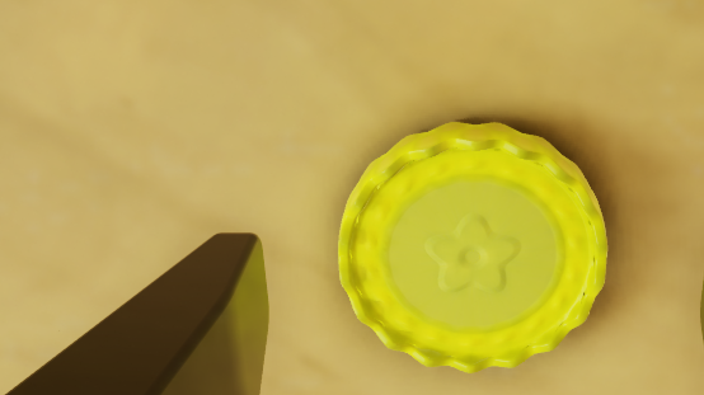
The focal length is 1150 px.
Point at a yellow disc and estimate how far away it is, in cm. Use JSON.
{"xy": [442, 264], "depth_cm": 13.7}
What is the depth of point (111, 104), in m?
0.132
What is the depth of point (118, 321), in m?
0.089
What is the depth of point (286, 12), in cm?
12.7
